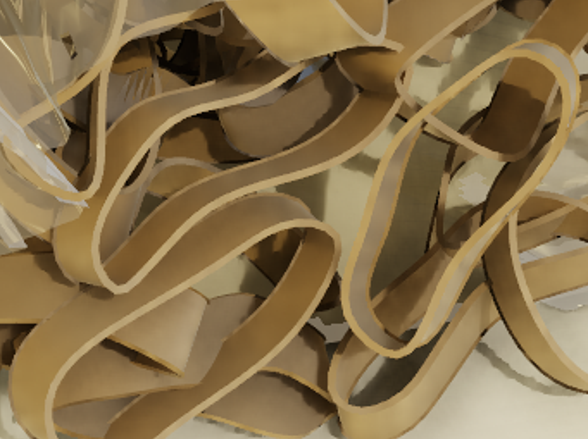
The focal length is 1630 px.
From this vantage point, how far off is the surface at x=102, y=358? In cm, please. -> 24.3 centimetres
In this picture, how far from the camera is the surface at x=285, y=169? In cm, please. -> 23.5 centimetres
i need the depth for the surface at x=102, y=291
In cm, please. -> 23.6 centimetres
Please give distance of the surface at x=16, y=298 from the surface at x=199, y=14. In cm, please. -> 5.5 centimetres
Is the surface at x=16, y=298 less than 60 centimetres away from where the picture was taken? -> yep
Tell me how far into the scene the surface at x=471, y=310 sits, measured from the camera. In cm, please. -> 25.4 centimetres
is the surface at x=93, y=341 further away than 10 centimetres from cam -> yep
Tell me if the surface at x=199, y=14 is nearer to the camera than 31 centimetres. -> yep
